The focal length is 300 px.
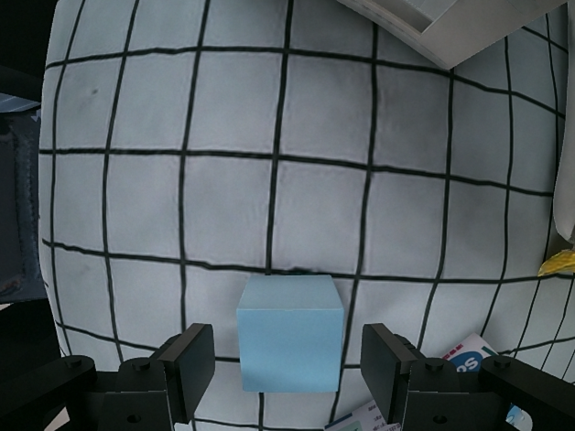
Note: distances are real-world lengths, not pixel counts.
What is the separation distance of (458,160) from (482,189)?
0.065 feet

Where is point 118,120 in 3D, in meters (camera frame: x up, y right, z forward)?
(0.043, -0.077, 0.118)

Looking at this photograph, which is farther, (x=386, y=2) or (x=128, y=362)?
(x=386, y=2)

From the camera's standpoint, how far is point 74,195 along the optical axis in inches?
4.76

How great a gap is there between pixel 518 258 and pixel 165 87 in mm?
191

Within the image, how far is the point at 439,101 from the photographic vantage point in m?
0.12

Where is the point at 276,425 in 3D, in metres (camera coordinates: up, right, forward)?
(-0.115, -0.006, 0.138)

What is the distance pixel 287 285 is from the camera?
0.374 ft

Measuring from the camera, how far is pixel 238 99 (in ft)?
0.39

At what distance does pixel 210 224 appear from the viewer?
12.4 centimetres

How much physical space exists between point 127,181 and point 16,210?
11.94 inches

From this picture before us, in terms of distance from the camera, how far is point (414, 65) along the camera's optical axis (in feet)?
0.38

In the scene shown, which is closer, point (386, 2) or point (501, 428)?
point (501, 428)

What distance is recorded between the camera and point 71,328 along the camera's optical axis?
0.427ft

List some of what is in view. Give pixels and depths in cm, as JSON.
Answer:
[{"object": "light blue cube", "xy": [302, 329], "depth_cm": 9.3}]

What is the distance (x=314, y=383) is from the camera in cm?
9.6

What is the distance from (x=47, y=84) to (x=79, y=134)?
43 millimetres
